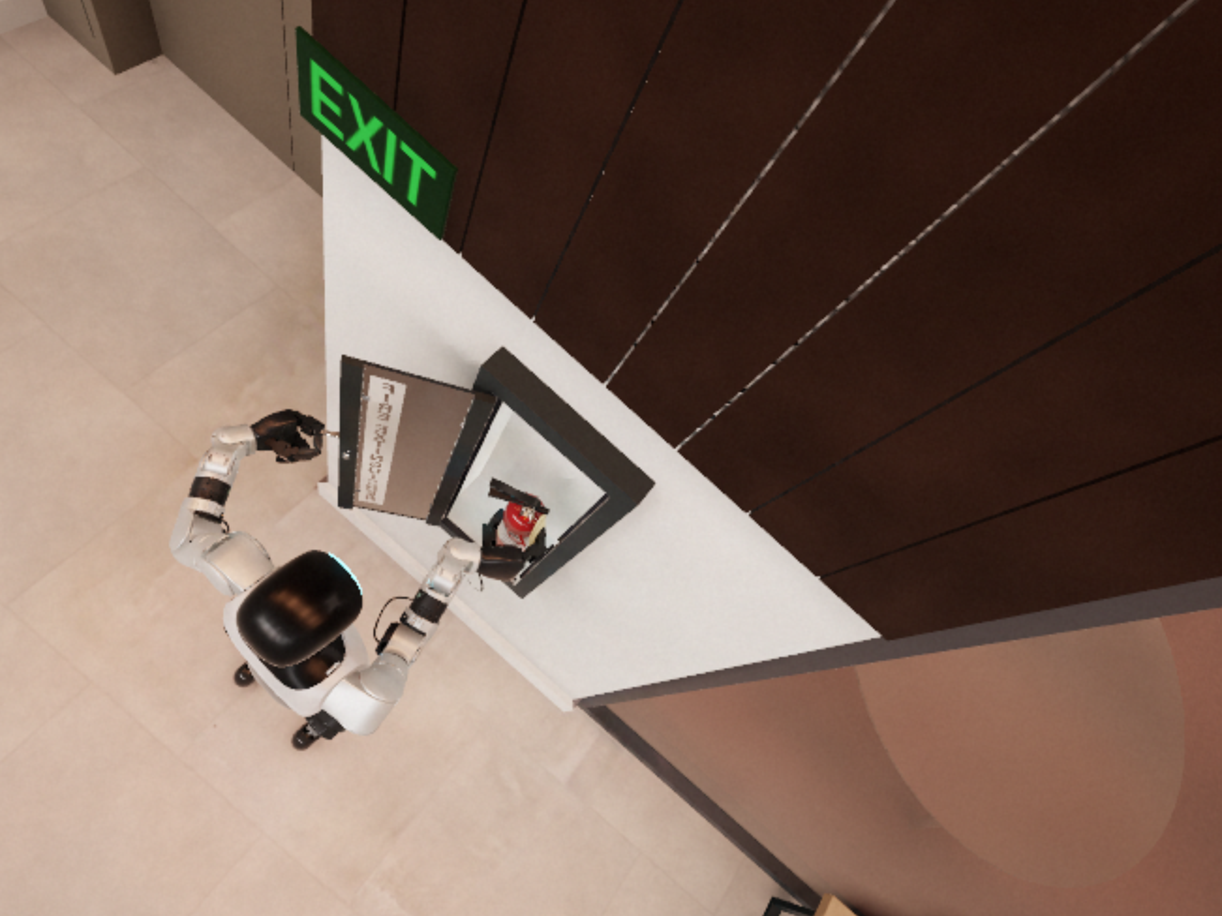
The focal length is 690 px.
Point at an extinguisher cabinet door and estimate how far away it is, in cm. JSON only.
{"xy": [378, 464], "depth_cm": 126.3}
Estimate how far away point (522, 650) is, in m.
2.050
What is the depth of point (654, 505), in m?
1.033
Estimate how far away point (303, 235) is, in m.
2.434
